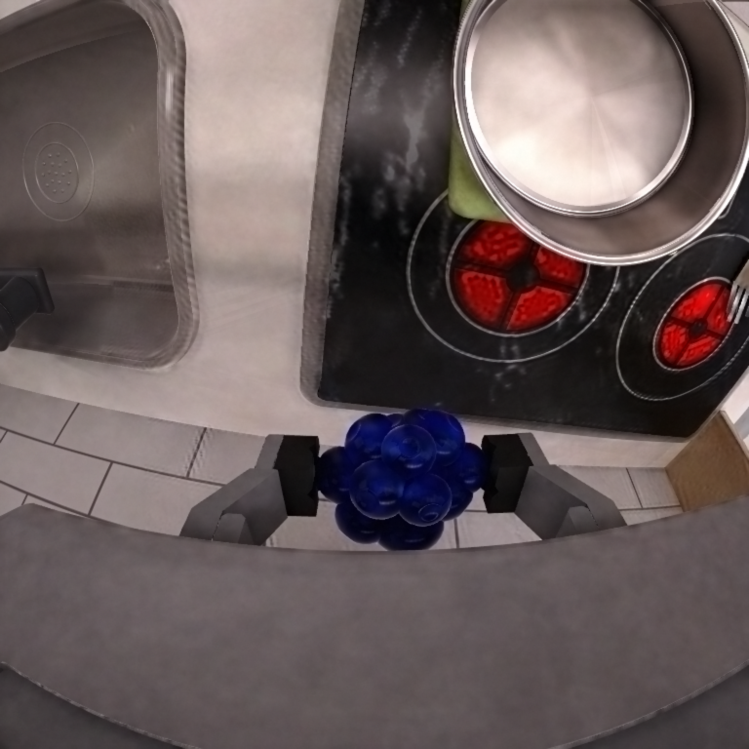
Input: How much farther forward along the tool axis is the fork at (733, 297) than the fingertips in inches? Answer in JSON.
Output: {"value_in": 1.8}
Input: Would the gripper have to move left or right to meet the fork at (733, 297)? Answer in JSON.
Output: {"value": "right"}
Input: Looking at the wrist camera feed, what's the up/down separation between the fork at (733, 297) and the gripper's pointing line in inches? Answer in JSON. Use signs: + is down.
Output: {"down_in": -1.8}
